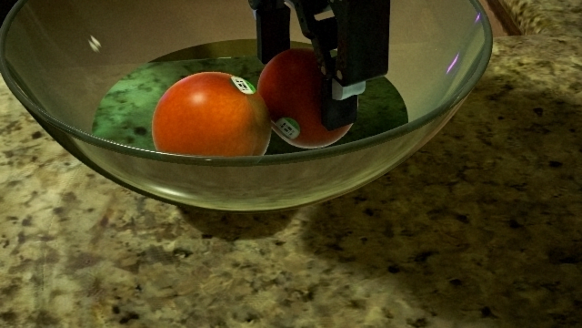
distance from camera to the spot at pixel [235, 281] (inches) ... 20.1
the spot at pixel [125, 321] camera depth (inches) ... 19.2
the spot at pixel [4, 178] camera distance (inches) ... 23.2
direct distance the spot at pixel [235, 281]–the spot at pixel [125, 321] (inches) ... 2.5
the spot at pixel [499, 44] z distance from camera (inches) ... 28.6
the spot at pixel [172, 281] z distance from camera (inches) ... 20.1
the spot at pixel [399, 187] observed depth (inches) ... 22.8
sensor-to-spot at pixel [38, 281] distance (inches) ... 20.2
